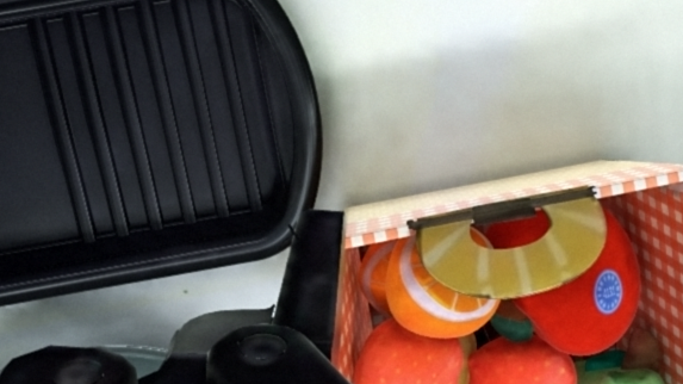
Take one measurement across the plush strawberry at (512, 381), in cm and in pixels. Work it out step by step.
Physical size ~ 5.4 cm
Edges: (468, 383), (576, 380)
Apparent size = sqrt((576 - 468)**2 + (383 - 380)**2) = 108 px
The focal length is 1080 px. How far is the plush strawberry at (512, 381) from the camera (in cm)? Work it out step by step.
Distance = focal length * physical size / apparent size = 1080 * 5.4 / 108 = 54.0 cm
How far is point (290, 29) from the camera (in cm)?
51.4
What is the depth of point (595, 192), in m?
0.472
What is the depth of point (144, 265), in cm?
53.6
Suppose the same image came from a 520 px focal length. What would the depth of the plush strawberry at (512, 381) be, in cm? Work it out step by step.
Distance = focal length * physical size / apparent size = 520 * 5.4 / 108 = 26.0 cm
